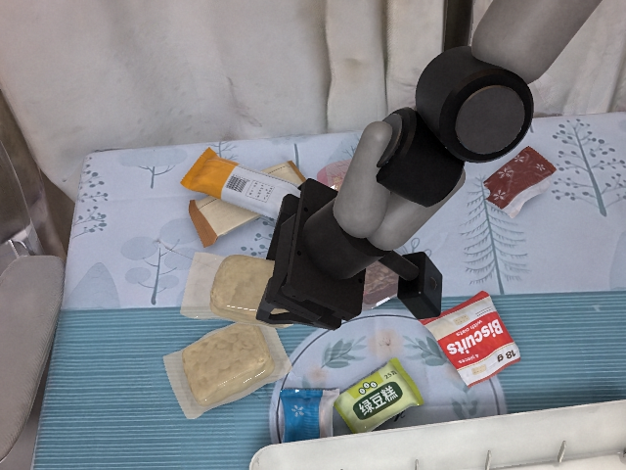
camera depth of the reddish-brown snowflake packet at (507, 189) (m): 0.89
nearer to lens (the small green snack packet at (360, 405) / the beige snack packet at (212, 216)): small green snack packet
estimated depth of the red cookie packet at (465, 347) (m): 0.78
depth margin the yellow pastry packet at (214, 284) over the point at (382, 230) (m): 0.11
